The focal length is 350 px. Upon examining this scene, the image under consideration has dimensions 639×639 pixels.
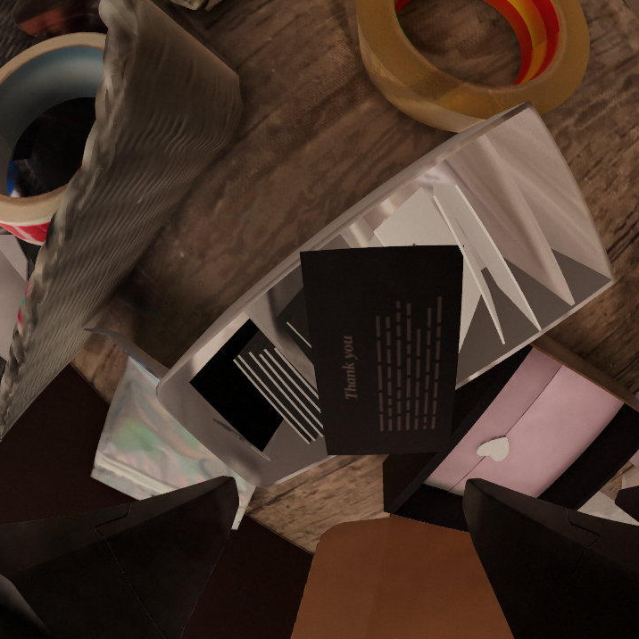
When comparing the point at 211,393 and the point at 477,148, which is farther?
the point at 211,393

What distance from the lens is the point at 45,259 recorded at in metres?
0.09

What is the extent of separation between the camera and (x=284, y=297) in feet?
0.53

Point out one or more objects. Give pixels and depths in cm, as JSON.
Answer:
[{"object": "black thank-you card", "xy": [380, 373], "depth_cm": 12.8}]

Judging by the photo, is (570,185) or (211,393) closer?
(570,185)

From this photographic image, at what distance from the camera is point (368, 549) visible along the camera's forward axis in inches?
7.84

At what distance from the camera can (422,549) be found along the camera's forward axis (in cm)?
20.8

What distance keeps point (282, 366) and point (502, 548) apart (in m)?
0.11

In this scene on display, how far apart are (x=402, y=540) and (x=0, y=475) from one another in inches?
12.66

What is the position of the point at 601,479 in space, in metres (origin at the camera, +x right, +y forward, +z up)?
(0.219, 0.192, -0.127)

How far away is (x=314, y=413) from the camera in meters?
0.16

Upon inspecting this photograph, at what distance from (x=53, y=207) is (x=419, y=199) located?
0.500ft

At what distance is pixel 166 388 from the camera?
0.16m

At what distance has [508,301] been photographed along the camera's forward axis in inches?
5.76

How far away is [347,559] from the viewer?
0.19 meters

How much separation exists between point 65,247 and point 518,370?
0.25 meters

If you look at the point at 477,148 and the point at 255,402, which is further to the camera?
the point at 255,402

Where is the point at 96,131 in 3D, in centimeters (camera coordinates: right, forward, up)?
(-6.1, 7.2, 5.0)
